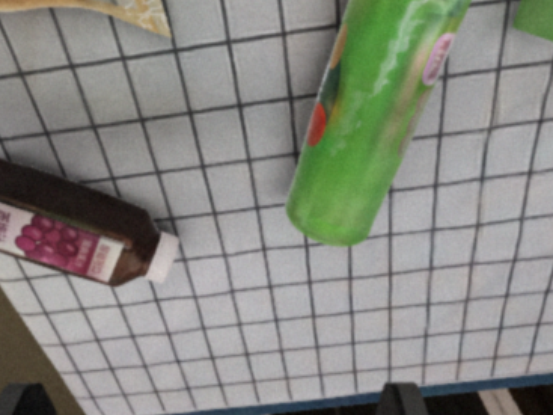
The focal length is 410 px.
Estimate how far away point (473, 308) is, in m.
0.414
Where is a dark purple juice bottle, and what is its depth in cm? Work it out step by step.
Location: (107, 228)
Opposite edges: (43, 266), (71, 179)
Apparent span = sqrt((71 - 43)**2 + (266 - 179)**2) = 91 px
Actual span ~ 6.9 cm
Depth = focal length * actual span / apparent span = 410 * 6.9 / 91 = 31.1 cm
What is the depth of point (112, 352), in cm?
44.2
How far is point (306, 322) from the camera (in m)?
0.422
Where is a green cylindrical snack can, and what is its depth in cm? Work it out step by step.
Location: (381, 38)
Opposite edges: (333, 50), (431, 93)
Apparent span = sqrt((431 - 333)**2 + (93 - 50)**2) = 107 px
Actual span ~ 6.4 cm
Depth = focal length * actual span / apparent span = 410 * 6.4 / 107 = 24.5 cm
